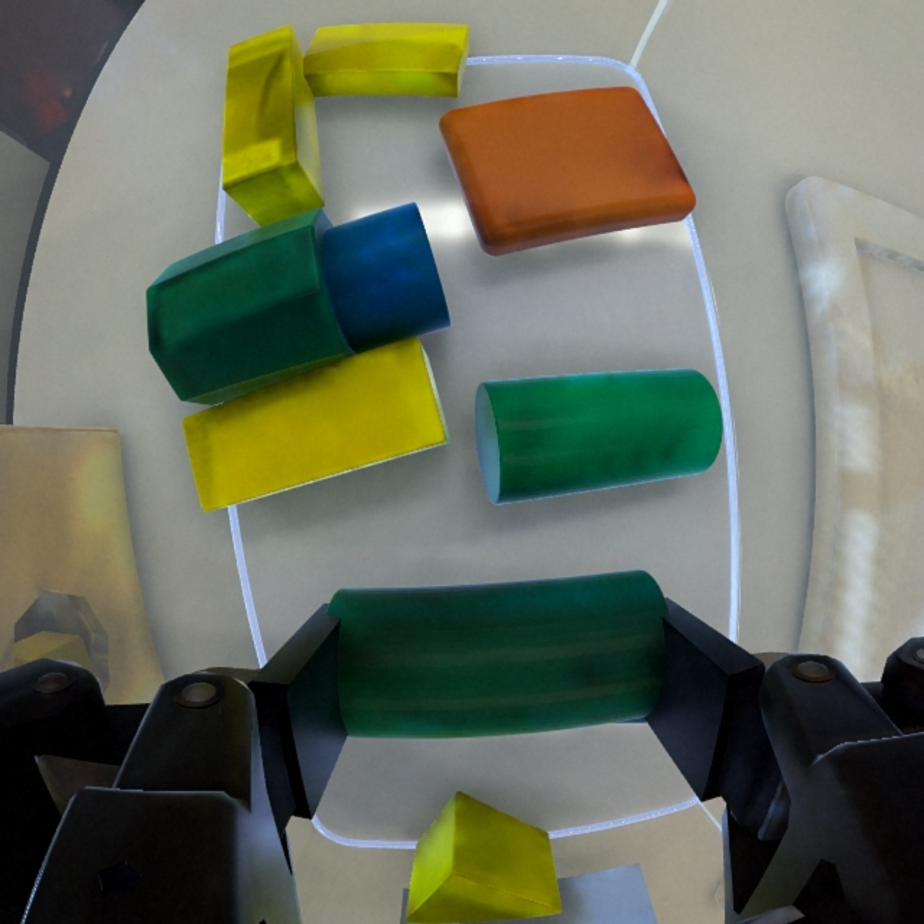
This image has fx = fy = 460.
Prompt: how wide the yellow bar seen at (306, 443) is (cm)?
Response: Around 2.5 centimetres

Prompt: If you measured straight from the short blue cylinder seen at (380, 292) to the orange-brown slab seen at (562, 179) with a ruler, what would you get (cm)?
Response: Around 6.2 centimetres

